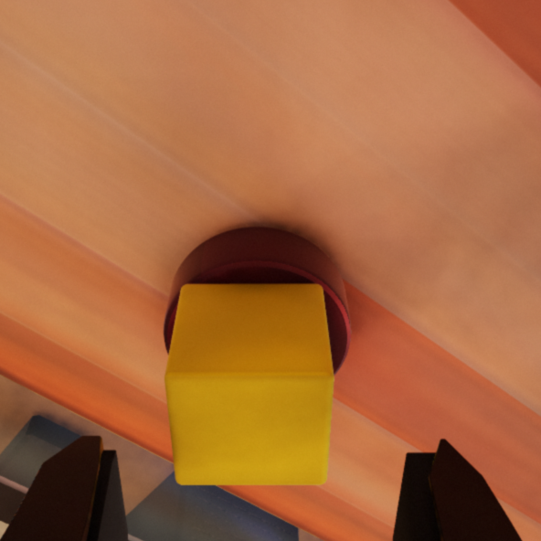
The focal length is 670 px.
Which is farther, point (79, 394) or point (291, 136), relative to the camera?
point (79, 394)

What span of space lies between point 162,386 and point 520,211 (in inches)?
3.94

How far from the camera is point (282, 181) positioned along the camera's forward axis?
0.483ft

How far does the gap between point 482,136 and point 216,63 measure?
5.8 centimetres

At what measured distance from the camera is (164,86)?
13.6 cm

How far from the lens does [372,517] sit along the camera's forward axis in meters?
0.21

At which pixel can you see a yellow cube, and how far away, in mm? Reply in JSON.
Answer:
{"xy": [273, 337], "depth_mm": 125}

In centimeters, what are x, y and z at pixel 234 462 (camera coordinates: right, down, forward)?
(-0.7, 3.7, 12.8)

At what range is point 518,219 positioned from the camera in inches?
6.02

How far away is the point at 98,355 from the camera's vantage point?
17.4cm

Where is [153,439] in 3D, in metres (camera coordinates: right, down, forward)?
(-0.033, 0.048, 0.191)

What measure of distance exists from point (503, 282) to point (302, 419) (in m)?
0.07

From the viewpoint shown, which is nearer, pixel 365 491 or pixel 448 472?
pixel 448 472

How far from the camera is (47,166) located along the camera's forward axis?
0.14m

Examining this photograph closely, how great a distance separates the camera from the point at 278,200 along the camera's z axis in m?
0.15

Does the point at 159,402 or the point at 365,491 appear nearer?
the point at 159,402

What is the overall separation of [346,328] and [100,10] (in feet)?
0.27

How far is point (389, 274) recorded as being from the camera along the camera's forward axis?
161 millimetres
